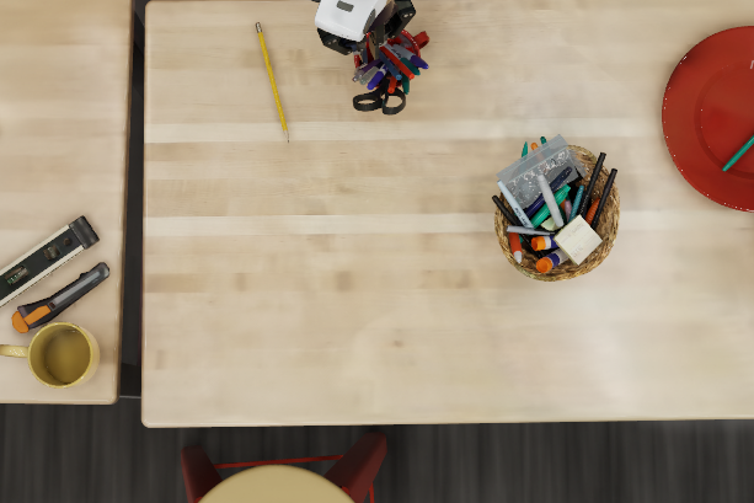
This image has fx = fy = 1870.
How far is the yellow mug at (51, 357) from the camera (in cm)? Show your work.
Real size ≈ 8.4 cm
Opposite edges: (39, 329), (64, 388)
Size in the image = sqrt((64 - 39)^2 + (388 - 329)^2) = 64 px
Depth = focal length * real size / size in the image = 1870 * 8.4 / 64 = 245.4 cm
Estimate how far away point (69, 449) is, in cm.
345.8
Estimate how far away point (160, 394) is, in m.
2.563
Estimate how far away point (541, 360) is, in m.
2.579
